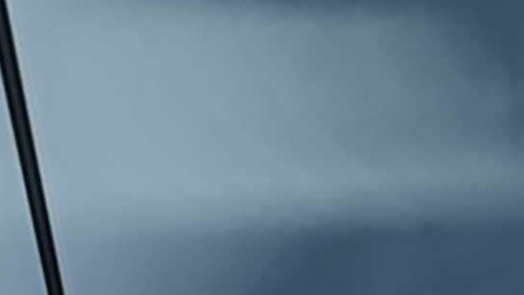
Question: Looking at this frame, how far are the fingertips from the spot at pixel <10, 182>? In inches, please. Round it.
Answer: 8

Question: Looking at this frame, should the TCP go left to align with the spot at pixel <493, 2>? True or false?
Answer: false

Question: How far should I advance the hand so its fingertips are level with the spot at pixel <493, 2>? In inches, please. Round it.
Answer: 6

